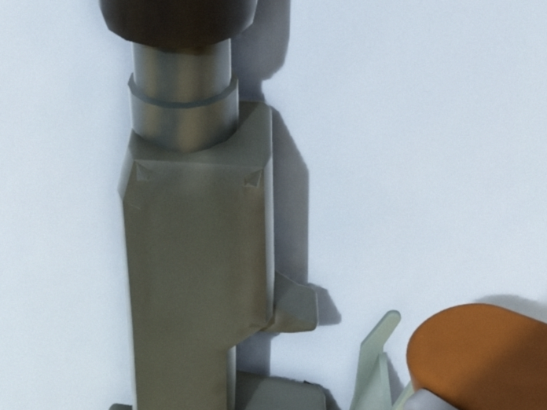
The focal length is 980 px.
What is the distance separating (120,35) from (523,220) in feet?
0.26

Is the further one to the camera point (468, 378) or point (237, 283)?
point (237, 283)

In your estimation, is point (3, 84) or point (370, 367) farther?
point (370, 367)

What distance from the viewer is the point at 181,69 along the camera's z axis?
0.437 feet

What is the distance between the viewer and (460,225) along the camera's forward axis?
0.17 metres

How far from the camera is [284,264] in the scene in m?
0.18

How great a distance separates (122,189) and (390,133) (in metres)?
0.05

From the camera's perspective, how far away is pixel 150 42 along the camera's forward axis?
0.13 m

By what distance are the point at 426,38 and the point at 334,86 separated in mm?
16

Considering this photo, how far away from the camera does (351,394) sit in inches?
7.74

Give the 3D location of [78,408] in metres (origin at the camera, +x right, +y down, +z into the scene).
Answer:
(-0.040, 0.042, 0.200)

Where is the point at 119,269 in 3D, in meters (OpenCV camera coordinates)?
(-0.028, 0.012, 0.177)

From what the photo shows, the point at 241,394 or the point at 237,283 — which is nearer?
the point at 237,283

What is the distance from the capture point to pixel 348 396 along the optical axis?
197 mm

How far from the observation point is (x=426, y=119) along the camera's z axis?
6.23 inches

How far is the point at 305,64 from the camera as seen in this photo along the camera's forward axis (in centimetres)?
15.2

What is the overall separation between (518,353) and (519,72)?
0.05 m
